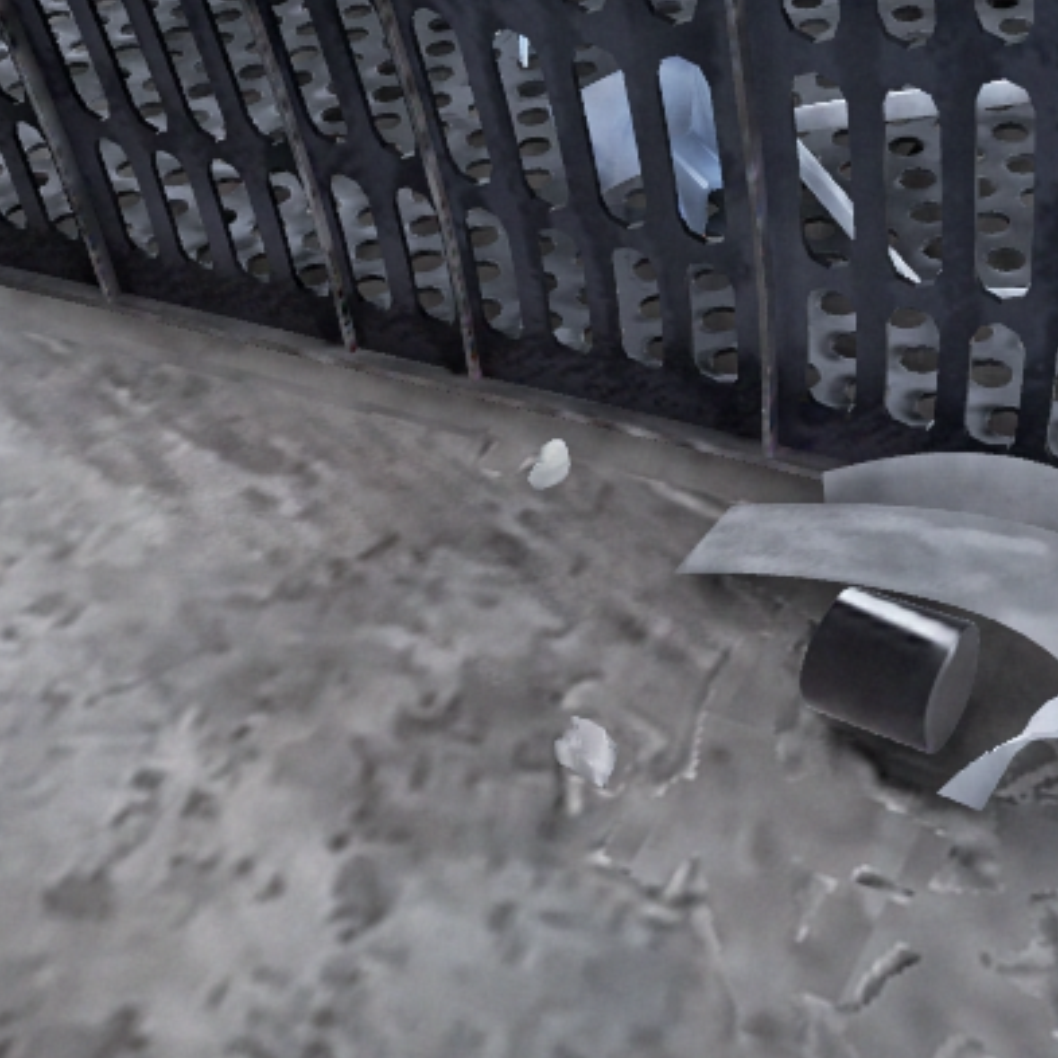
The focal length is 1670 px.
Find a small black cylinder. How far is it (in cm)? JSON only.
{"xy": [927, 682], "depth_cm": 25.1}
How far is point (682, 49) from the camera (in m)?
0.272
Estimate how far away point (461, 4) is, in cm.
28.6
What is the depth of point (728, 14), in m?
0.259
